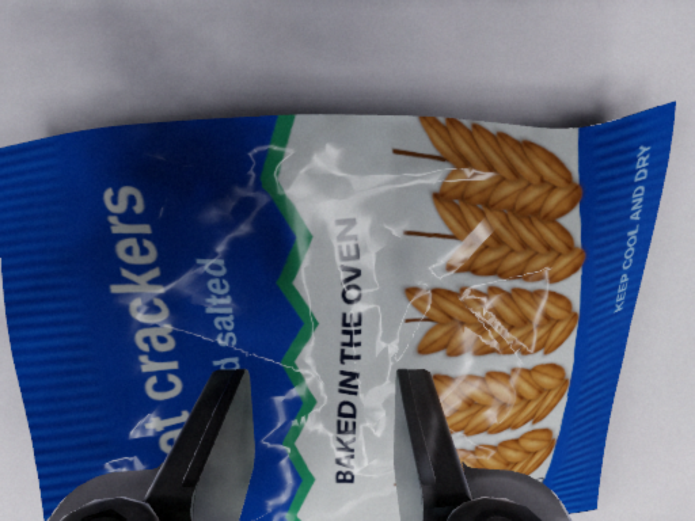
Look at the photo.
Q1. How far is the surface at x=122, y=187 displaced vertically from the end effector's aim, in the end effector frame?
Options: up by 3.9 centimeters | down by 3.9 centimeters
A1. up by 3.9 centimeters

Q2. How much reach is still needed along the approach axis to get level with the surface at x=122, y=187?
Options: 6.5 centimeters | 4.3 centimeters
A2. 4.3 centimeters

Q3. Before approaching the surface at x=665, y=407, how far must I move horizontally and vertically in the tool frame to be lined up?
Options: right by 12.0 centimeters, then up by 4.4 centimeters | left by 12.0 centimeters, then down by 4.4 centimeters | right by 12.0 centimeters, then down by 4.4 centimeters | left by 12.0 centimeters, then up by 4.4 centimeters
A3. right by 12.0 centimeters, then down by 4.4 centimeters

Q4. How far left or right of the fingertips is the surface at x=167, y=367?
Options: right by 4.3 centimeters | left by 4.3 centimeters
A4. left by 4.3 centimeters

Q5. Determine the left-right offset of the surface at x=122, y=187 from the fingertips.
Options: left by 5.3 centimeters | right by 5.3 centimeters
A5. left by 5.3 centimeters

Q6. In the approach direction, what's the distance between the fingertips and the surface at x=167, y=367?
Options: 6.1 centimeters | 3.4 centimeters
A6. 3.4 centimeters

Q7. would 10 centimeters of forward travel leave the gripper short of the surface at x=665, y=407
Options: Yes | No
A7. No

